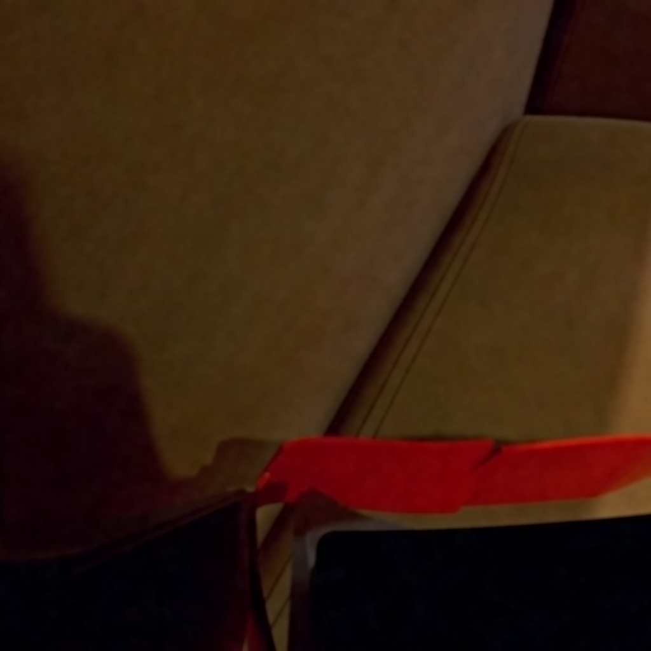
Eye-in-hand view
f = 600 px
Comparing point <590, 237> with point <108, 375>, the object at greater depth is point <590, 237>.
Comparing how far point <184, 641> and point <581, 452> are from the camera, the farther is point <581, 452>.
Of point <451, 356> and point <343, 447>, the camera is farther from point <451, 356>.
The depth of point <451, 337> is 24 cm.
